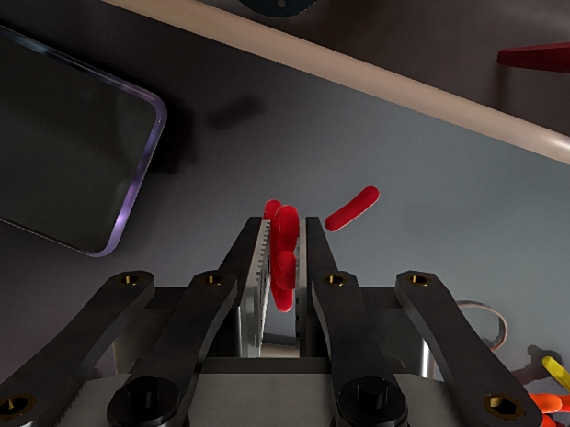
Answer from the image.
Query: Next, the distance between the black rounded slab near (22, 161) and point (91, 368). Use a full sentence.
Result: The distance separating the black rounded slab near (22, 161) and point (91, 368) is roughly 156mm.
Query: Say how much deeper the black rounded slab near (22, 161) sits than point (115, 328). Use a full sentence.
Result: The additional distance from the camera to the black rounded slab near (22, 161), beyond point (115, 328), is 114mm.
Query: Need depth of the small red flower near (284, 261) from the camera. Use a full sentence.
Result: The distance between the lens and the small red flower near (284, 261) is 162mm.
Query: Is point (556, 246) more than 100mm from where the picture was taken?
Result: yep
Query: What is the depth value of point (116, 186)? Use a full sentence.
Result: In this image, the depth of point (116, 186) is roughly 217mm.
Query: Which is farther from the spot the photo was taken from, point (267, 220) or point (91, 368)? Use a full sentence.
Result: In terms of distance to the camera, between point (267, 220) and point (91, 368) the larger belongs to point (267, 220).
